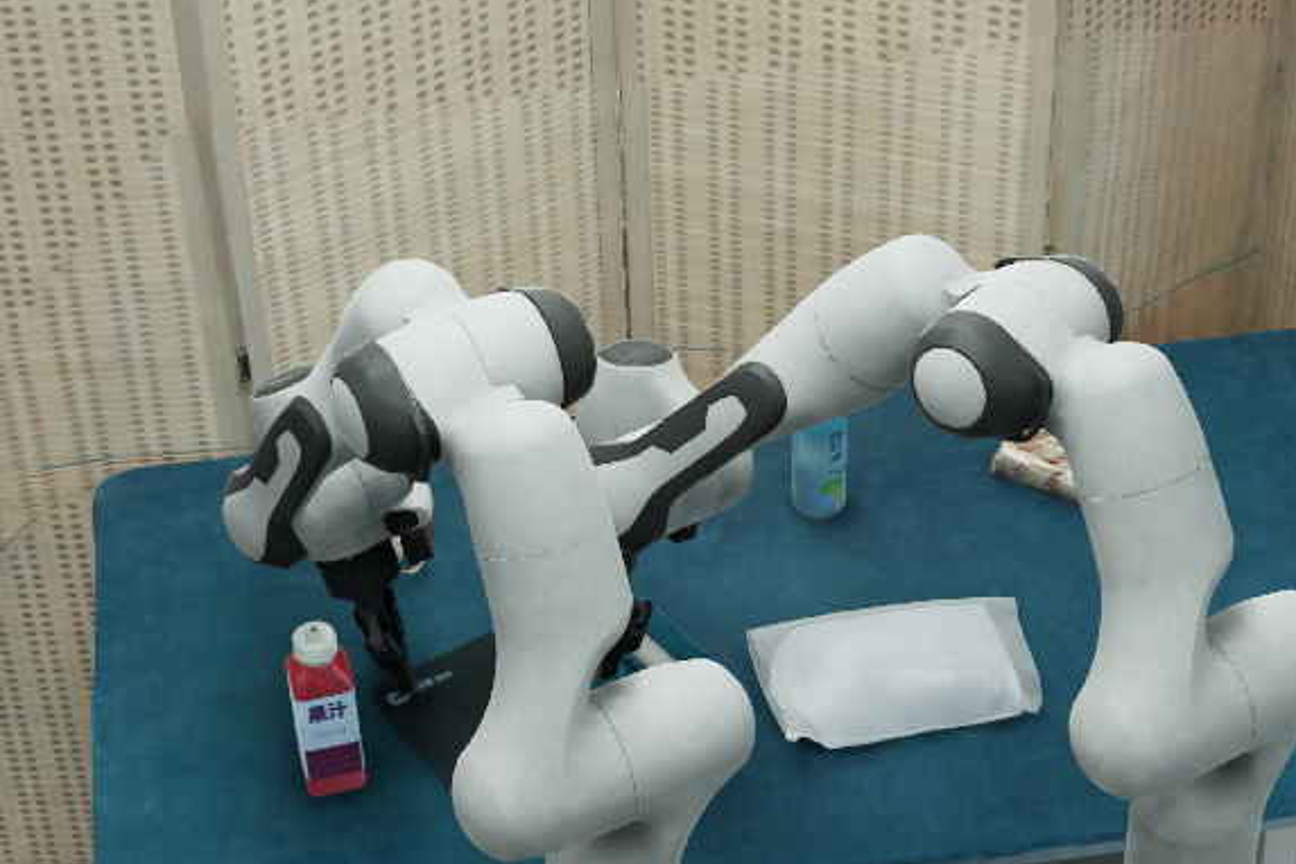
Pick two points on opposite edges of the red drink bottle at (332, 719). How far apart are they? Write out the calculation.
True span ≈ 6.1 cm
Opposite edges: (294, 725), (357, 716)
Apparent span = √((357 - 294)² + (725 - 716)²) = 64 px
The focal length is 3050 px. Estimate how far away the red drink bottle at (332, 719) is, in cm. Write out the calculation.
Distance from the camera = focal length × true span / apparent span = 3050 × 6.1 / 64 = 290.7 cm
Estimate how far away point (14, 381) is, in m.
3.244
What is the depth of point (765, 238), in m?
3.423
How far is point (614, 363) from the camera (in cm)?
273.7
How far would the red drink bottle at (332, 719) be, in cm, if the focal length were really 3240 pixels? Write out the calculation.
Distance from the camera = focal length × true span / apparent span = 3240 × 6.1 / 64 = 308.8 cm
